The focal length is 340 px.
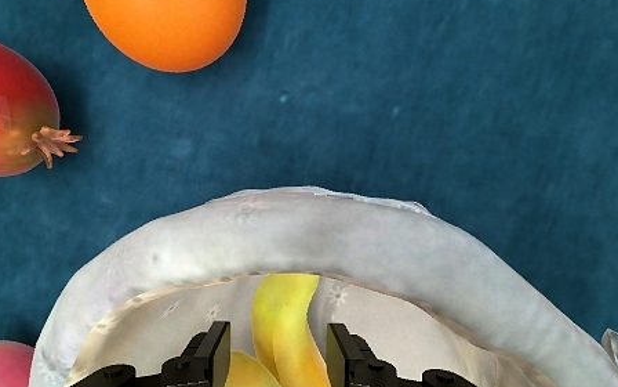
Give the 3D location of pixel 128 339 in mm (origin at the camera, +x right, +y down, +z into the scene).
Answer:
(-70, 57, 124)

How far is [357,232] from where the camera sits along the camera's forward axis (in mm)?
83

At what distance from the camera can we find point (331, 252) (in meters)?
0.082

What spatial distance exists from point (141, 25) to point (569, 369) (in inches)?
7.32

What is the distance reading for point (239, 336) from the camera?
214 mm

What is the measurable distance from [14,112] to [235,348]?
0.186 m

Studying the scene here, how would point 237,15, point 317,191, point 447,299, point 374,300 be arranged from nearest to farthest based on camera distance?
point 447,299
point 317,191
point 237,15
point 374,300

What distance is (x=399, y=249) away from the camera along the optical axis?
82 mm

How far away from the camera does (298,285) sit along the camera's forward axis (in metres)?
0.167

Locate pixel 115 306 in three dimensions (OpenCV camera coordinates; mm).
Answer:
(-55, 32, 91)

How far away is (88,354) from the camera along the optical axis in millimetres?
102

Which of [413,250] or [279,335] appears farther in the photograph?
[279,335]

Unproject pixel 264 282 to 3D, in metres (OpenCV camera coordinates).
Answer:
(-0.024, 0.047, 0.177)

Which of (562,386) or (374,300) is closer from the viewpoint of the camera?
(562,386)

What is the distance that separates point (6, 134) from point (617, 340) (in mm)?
279

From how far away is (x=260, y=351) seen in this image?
181 millimetres

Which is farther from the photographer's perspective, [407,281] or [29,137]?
[29,137]

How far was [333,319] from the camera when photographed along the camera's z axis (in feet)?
0.673

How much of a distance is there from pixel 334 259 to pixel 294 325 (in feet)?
0.359

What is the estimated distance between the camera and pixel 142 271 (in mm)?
88

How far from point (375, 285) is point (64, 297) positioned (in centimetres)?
9.3

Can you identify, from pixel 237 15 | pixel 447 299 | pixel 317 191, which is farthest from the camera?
pixel 237 15

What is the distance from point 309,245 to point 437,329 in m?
0.147
